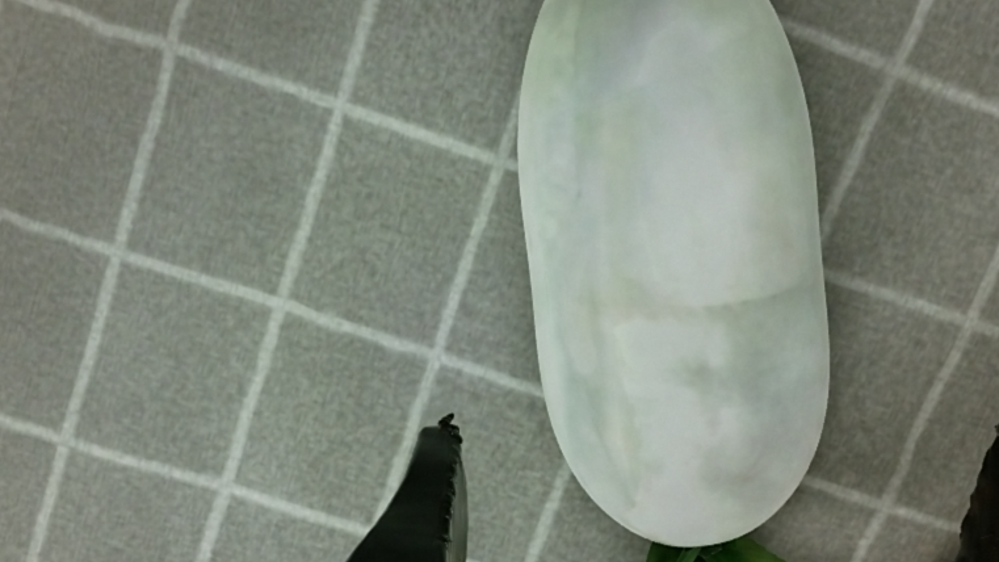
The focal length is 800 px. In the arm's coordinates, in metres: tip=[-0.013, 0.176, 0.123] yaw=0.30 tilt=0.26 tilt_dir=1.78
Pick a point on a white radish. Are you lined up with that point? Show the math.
White radish: pixel (689, 214)
Going straight down, the gripper lands at: (665, 430)
Error right in the picture ≈ 0.001 m
Error up in the picture ≈ 0.040 m
Picture right, in the arm's axes = (cos(yaw), sin(yaw)) = (cos(0.30), sin(0.30)) = (0.955, 0.296)
Picture up, in the arm's axes = (-sin(yaw), cos(yaw)) = (-0.296, 0.955)
Move = error right × picture right + error up × picture up = 0.001 × (0.955, 0.296) + 0.040 × (-0.296, 0.955) = (-0.011, 0.038) m
Target = tip + move = (-0.013, 0.176) + (-0.011, 0.038) = (-0.024, 0.214) m
Length of the move = √((-0.011)² + 0.038²) = 0.040 m
Lined up (within 0.02 m)? 0.040 ≥ 0.02, so no
